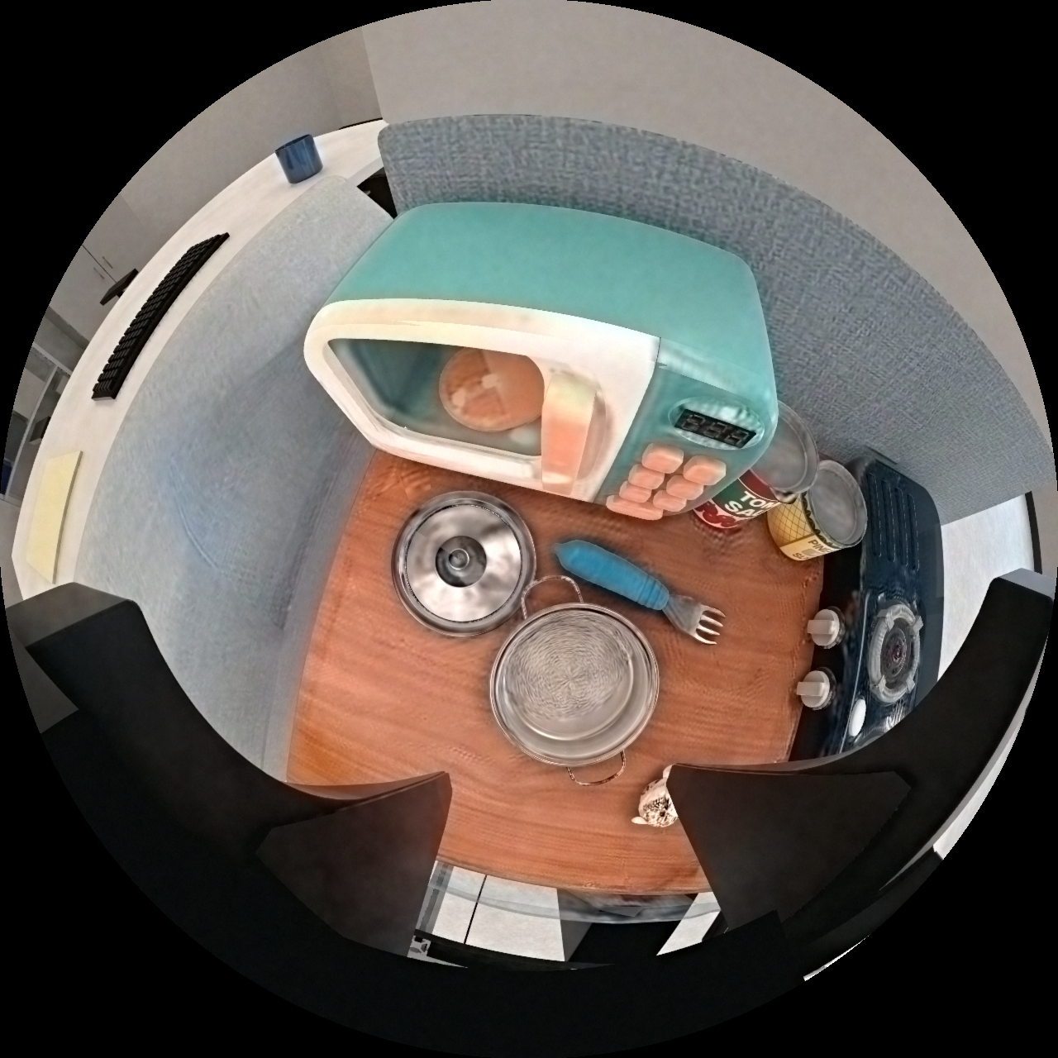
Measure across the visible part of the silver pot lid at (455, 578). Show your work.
Physical size ≈ 9.9 cm
Edge pixels: (431, 629), (495, 496)
Size in pixels = √((495 − 431)² + (629 − 496)²) = 148 px
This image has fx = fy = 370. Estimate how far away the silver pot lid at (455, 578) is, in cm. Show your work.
Depth = focal length × physical size / size in pixels = 370 × 9.9 / 148 = 24.8 cm
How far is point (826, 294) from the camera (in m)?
0.14
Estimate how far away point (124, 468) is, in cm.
14.8
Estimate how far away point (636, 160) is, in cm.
11.0
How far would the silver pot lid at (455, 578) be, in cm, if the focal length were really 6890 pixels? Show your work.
Depth = focal length × physical size / size in pixels = 6890 × 9.9 / 148 = 460.9 cm
